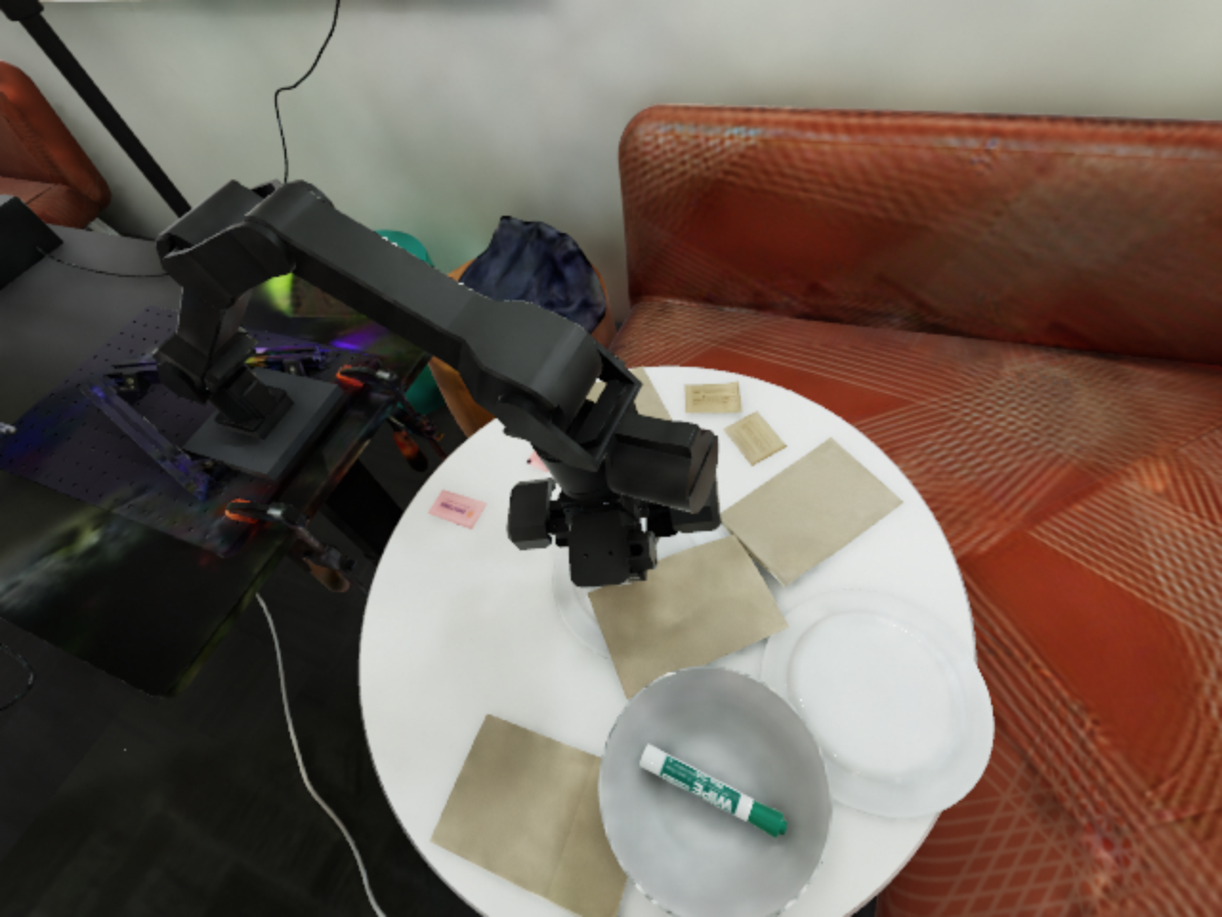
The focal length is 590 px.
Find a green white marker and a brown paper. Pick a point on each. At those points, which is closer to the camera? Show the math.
Green white marker: at (720, 791), depth ≈ 46.4 cm
Brown paper: at (816, 530), depth ≈ 60.7 cm
Comparison: 46.4 < 60.7
Answer: green white marker
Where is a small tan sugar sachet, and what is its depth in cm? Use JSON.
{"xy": [747, 436], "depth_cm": 68.3}
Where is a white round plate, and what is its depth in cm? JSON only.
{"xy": [858, 648], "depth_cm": 52.6}
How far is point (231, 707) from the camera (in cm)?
132.4
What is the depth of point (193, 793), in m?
1.229
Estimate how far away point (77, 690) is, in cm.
140.0
